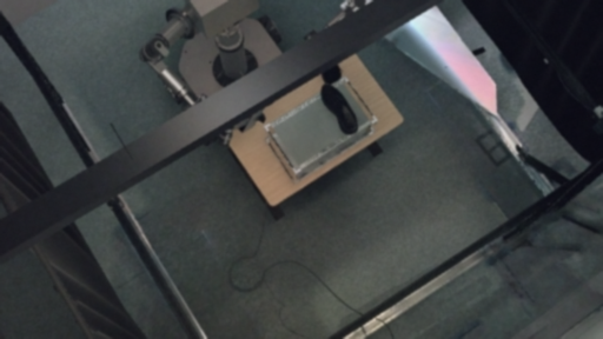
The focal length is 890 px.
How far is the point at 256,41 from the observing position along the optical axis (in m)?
4.901

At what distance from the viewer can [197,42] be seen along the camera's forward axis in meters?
4.901

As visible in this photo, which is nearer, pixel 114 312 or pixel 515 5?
pixel 114 312

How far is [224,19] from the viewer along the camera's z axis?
4059 mm

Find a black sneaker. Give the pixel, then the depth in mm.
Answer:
[348, 123], 4137 mm

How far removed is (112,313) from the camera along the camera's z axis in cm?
378.5

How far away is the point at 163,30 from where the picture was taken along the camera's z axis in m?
3.923

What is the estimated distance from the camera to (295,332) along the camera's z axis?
4753mm

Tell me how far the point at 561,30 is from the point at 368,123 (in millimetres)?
1089

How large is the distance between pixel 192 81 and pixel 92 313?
2034mm

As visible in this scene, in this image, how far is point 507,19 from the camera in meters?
4.875

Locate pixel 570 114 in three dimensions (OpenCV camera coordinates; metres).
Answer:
(1.451, -0.295, 4.810)

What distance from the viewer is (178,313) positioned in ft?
12.361

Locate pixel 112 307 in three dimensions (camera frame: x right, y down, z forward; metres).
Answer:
(-0.807, 0.591, 3.807)

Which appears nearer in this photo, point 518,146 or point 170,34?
point 170,34

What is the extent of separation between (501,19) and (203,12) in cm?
185.0

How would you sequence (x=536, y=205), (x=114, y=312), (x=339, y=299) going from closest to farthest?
(x=114, y=312)
(x=536, y=205)
(x=339, y=299)

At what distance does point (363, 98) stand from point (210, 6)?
38.36 inches
